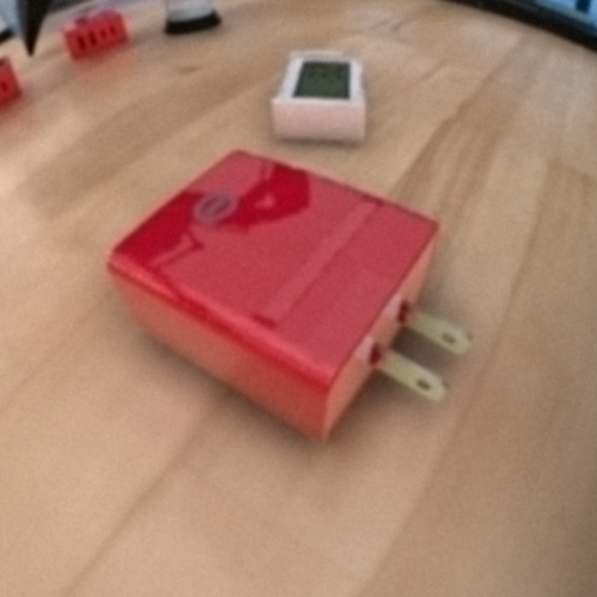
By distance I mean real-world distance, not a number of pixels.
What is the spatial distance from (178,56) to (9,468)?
257 mm

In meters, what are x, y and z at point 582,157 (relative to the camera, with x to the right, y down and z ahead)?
(0.131, -0.071, 0.163)

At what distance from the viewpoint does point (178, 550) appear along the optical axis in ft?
0.230

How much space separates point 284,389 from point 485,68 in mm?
253

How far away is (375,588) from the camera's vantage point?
0.065m

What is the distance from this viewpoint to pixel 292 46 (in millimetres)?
238

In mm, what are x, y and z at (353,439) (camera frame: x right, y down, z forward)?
(12, 29, 85)

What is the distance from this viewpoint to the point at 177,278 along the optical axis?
0.252 ft

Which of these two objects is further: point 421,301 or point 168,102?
point 168,102

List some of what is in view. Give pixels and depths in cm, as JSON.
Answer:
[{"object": "white digital timer", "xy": [313, 109], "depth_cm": 14.7}, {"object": "red plug charger", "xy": [296, 270], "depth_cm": 7.7}]

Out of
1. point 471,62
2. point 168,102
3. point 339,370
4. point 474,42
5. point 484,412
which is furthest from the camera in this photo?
point 474,42

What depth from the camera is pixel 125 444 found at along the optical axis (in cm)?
8.4

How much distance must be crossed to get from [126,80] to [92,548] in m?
0.247

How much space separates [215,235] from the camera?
0.084m

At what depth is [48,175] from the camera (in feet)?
0.521

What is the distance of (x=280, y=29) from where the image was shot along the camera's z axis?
26.7 centimetres

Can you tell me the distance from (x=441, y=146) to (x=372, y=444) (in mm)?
124

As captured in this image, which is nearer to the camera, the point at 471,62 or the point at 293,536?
the point at 293,536
